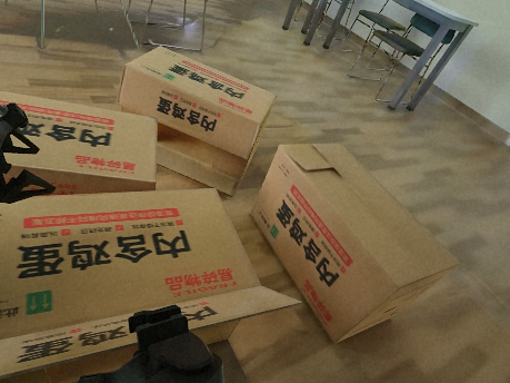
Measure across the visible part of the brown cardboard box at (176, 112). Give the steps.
Real span ≈ 62.1 cm
Endpoints: (118, 88), (256, 146)
Span in the image = √((256 − 118)² + (146 − 88)²) = 150 px
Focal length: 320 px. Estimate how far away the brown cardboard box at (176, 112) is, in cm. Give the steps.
Depth = focal length × real span ÷ span in the image = 320 × 62.1 ÷ 150 = 132.5 cm
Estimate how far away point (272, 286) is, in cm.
114.9
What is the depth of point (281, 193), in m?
1.172
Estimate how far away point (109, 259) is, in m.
0.681
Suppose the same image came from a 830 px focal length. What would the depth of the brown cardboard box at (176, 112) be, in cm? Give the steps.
Depth = focal length × real span ÷ span in the image = 830 × 62.1 ÷ 150 = 343.6 cm
